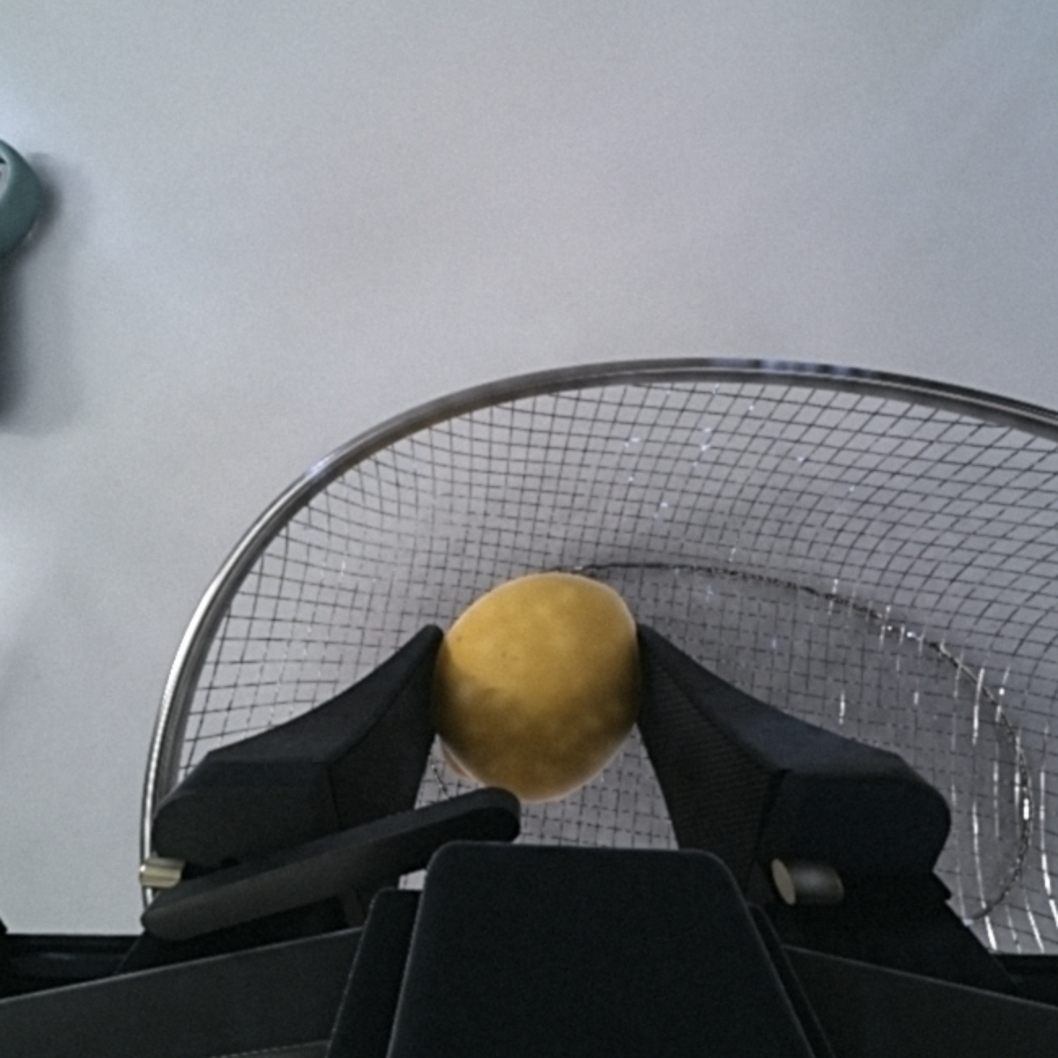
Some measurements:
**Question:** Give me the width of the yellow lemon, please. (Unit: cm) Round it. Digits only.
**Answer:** 5

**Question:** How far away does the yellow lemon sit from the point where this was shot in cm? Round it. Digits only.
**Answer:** 9

